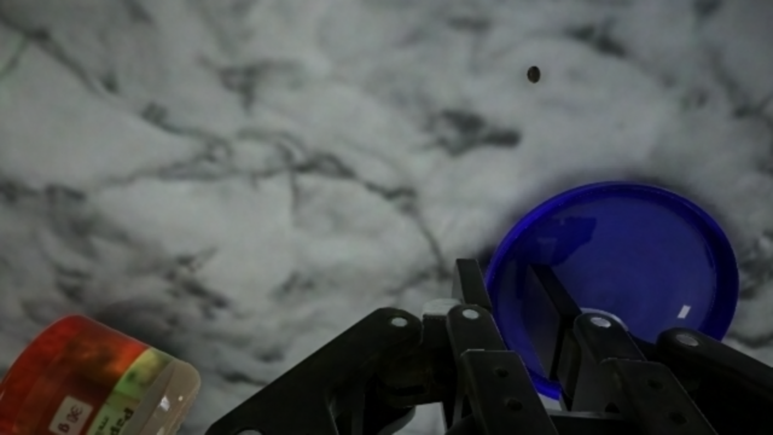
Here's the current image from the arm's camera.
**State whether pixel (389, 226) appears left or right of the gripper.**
left

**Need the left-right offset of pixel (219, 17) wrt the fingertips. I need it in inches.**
left: 4 inches

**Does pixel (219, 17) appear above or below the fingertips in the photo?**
above

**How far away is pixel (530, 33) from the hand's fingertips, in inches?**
3 inches

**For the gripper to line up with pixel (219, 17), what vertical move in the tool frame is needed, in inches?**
up: 3 inches

